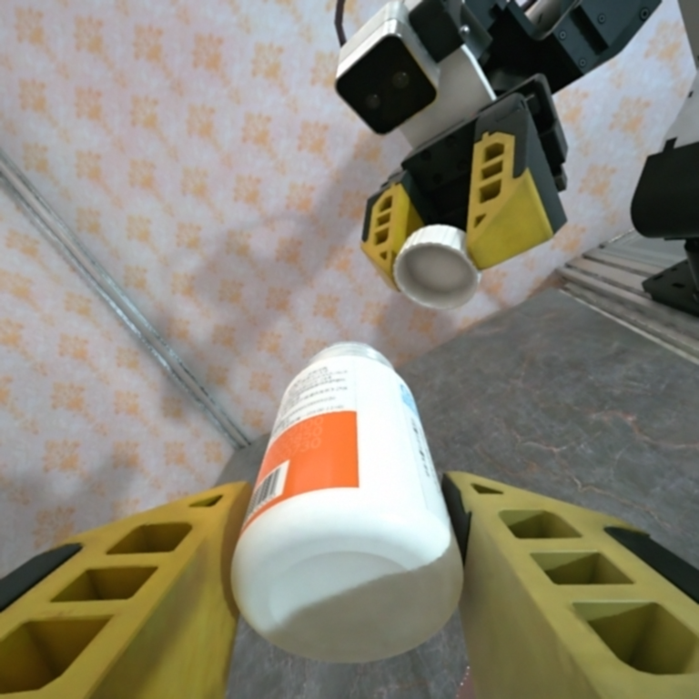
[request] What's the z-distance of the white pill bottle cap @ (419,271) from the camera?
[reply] roughly 0.196m
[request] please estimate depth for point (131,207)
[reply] roughly 0.672m
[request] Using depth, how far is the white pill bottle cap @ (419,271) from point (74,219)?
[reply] roughly 0.764m
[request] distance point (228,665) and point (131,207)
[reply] roughly 0.775m
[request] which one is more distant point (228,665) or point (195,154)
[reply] point (195,154)
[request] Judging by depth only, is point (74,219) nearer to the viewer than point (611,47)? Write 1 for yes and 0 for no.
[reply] 0
